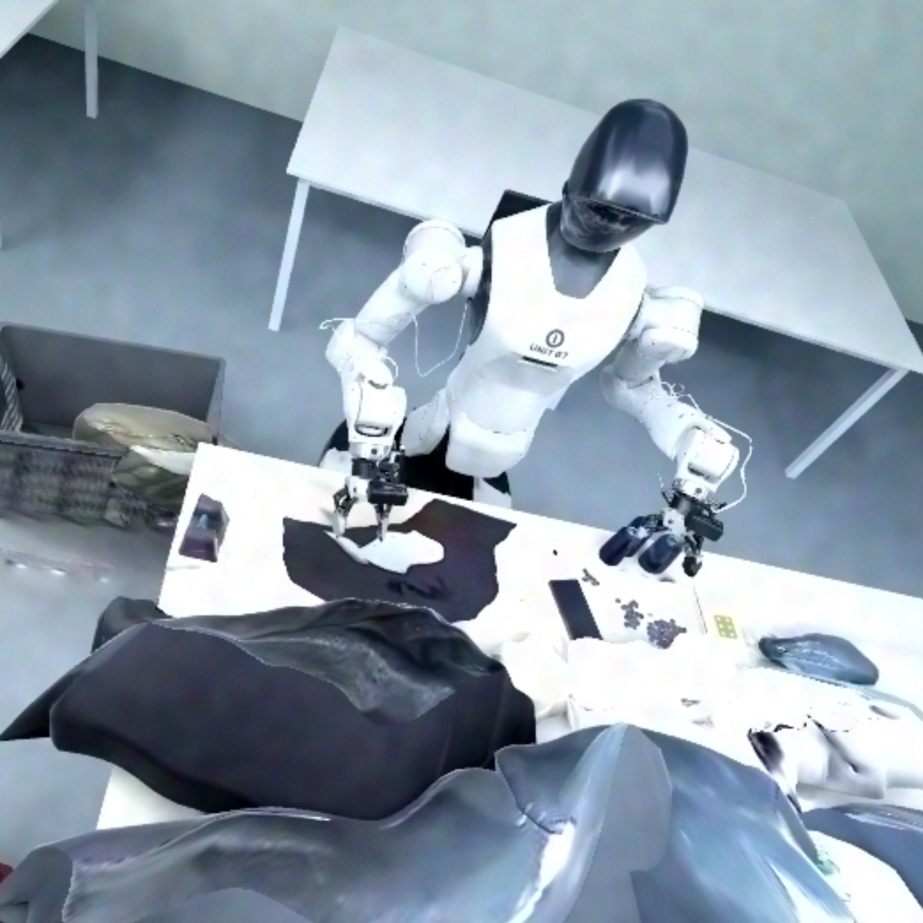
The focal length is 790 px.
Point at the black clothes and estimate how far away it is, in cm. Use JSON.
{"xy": [352, 717], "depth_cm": 122.5}
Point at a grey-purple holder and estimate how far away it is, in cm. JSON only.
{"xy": [216, 520], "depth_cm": 162.1}
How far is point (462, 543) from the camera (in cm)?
180.4
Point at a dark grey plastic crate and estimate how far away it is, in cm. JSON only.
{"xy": [39, 442], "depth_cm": 206.8}
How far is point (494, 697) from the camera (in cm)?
135.2
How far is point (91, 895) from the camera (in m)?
1.083
